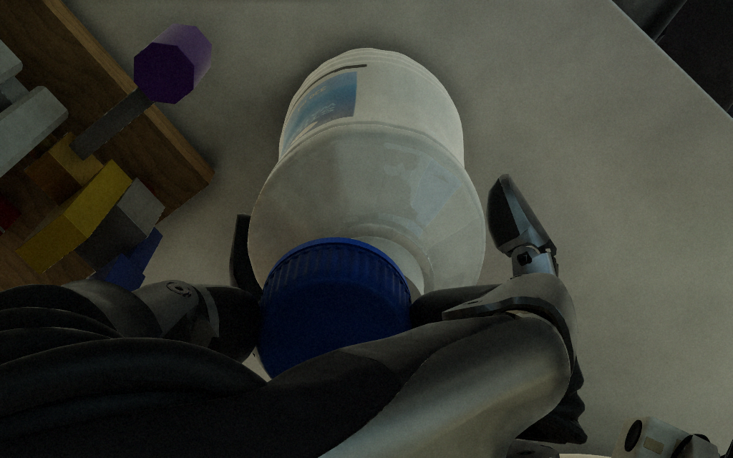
Taking the point at [260, 242] as the reference, the point at [416, 72] is farther away by 6.2 centimeters.
In this image, the depth of the point at [403, 94] is roughly 26.0 centimeters.
In this image, the depth of the point at [539, 336] is roughly 10.1 centimeters.
The direct distance between the point at [539, 336] and the point at [260, 242] works out to 13.0 centimeters.
Going straight from the point at [416, 72] to the point at [649, 442] covers 14.1 centimeters.
